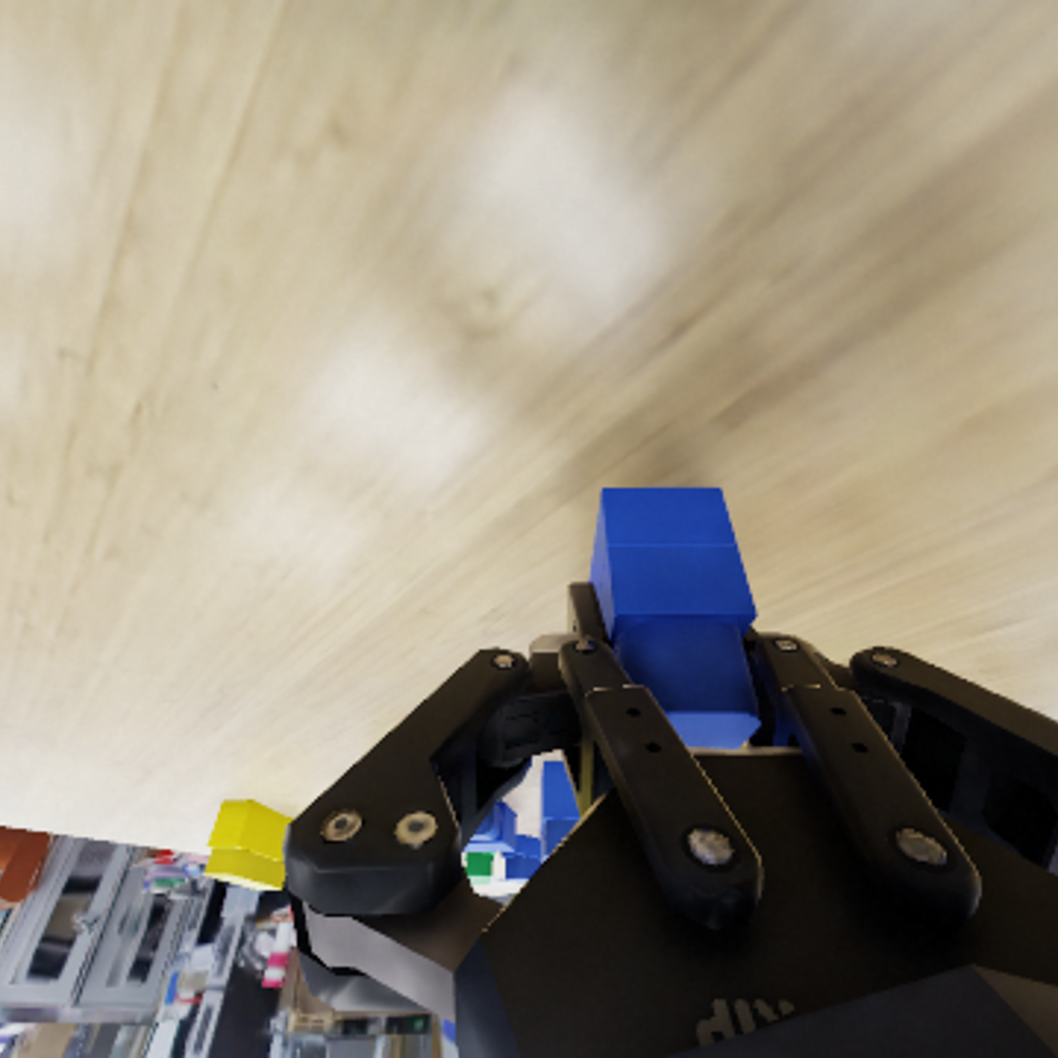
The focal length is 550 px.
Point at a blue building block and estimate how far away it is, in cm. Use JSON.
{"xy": [621, 512], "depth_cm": 13.8}
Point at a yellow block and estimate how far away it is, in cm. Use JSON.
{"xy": [248, 853], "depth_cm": 49.7}
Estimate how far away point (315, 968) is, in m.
0.08
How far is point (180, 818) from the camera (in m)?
0.57
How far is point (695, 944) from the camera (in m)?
0.06
